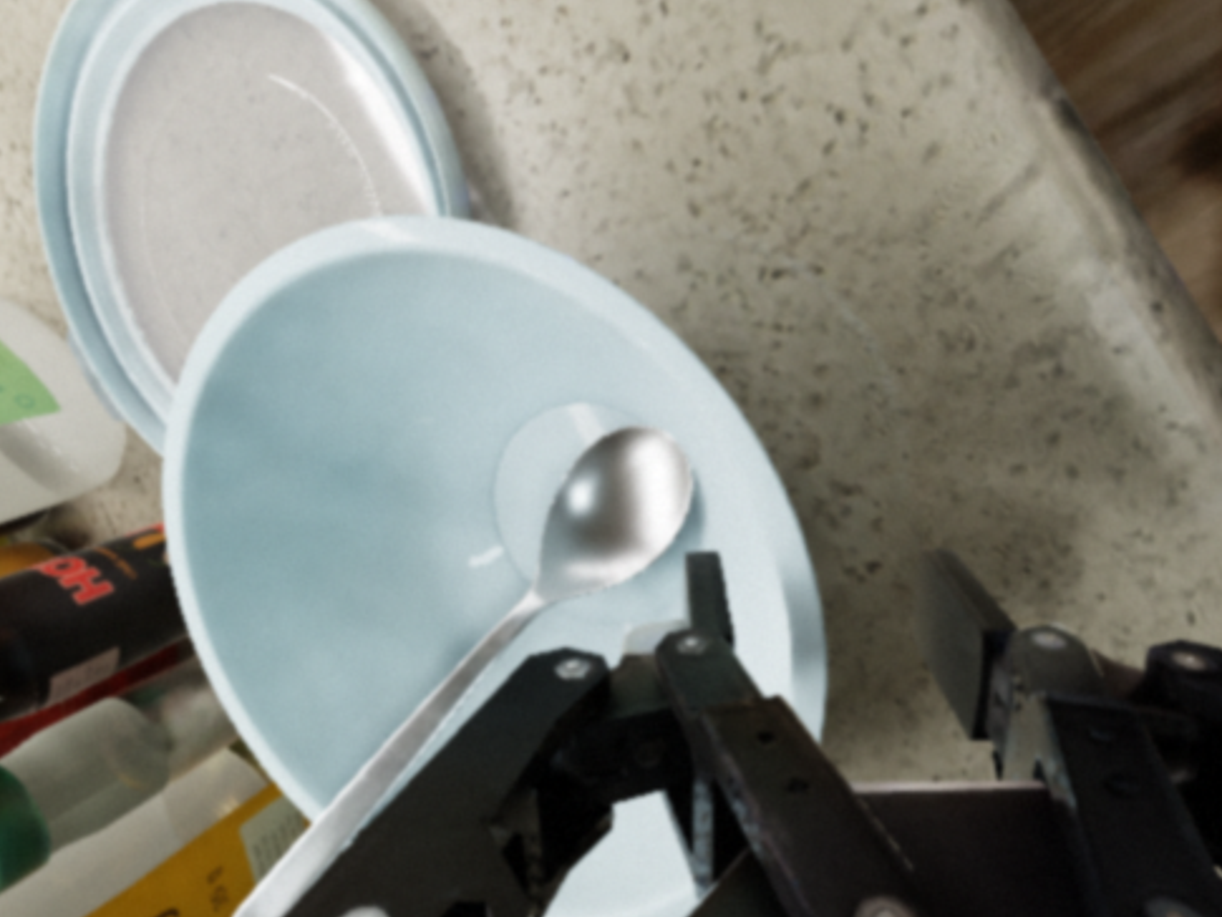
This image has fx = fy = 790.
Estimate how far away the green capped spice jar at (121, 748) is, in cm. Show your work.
Real size ≈ 4.1 cm
Edges: (93, 702), (151, 798)
Size in pixels = √((151 - 93)² + (798 - 702)²) = 112 px
Depth = focal length · real size / size in pixels = 790 · 4.1 / 112 = 28.9 cm
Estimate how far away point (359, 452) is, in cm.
24.9
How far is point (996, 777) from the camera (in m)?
0.127
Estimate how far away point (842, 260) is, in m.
0.212
